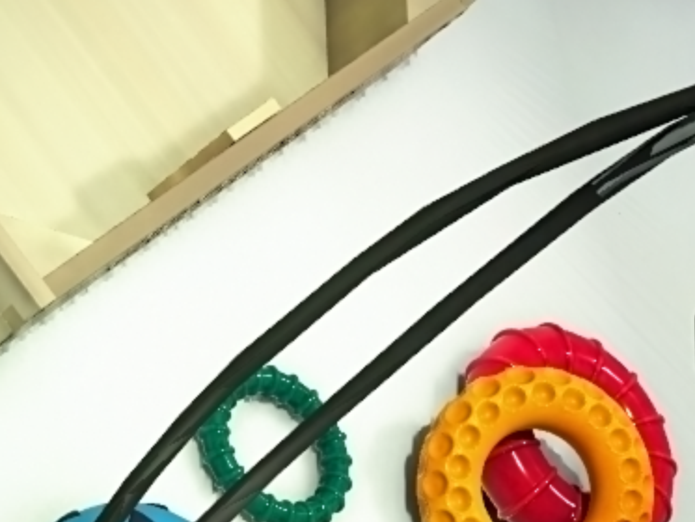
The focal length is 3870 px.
From the viewpoint of this photo, the thin green ring located at x=328, y=442 is 1.37 m away.
Looking through the camera, the point at x=681, y=68 is about 1.61 m away.
The direct distance between the thick orange-yellow ring located at x=530, y=396 and the thin green ring located at x=328, y=442 works out to 0.08 m.
The point at x=565, y=502 is at a depth of 1.41 m.
